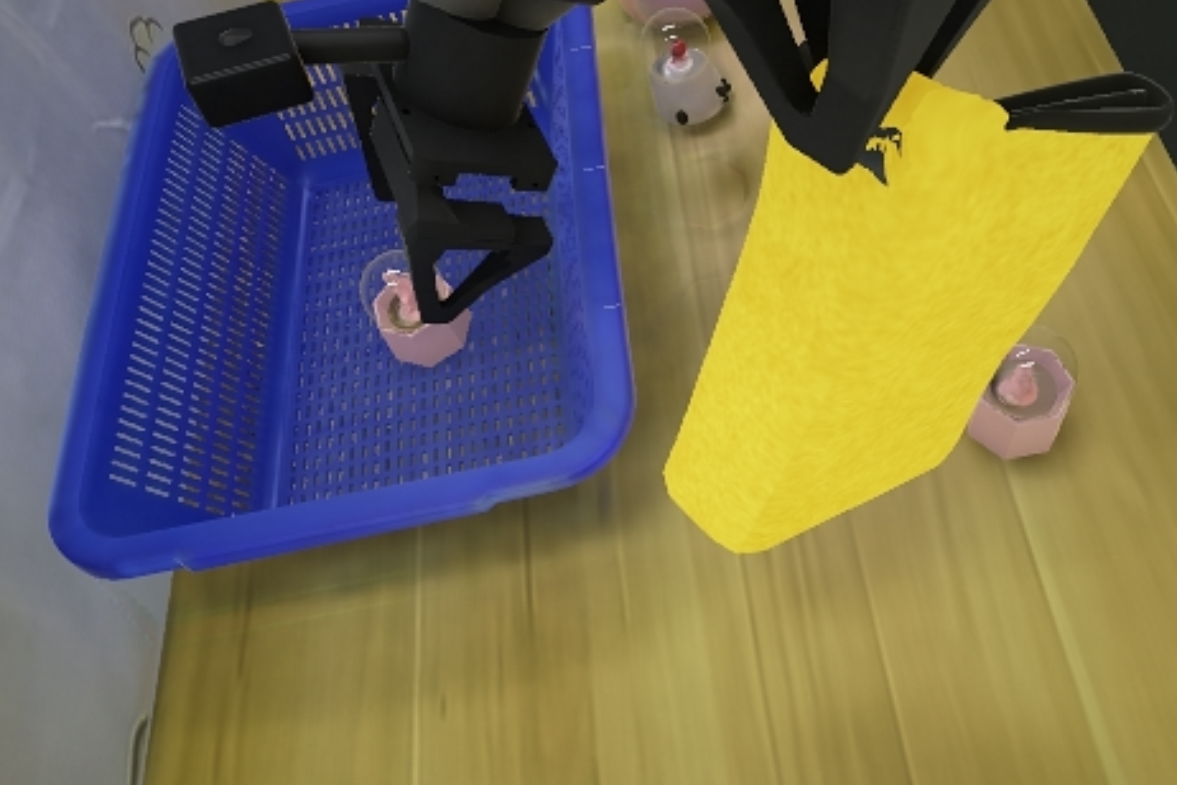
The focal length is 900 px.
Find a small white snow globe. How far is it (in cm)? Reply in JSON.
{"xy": [666, 62], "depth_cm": 53.2}
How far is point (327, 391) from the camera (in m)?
0.514
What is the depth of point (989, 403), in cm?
43.3
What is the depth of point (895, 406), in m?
0.239
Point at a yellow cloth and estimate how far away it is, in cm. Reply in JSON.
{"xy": [903, 312], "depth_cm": 19.7}
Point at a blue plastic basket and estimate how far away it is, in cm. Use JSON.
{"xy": [103, 531], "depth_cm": 38.7}
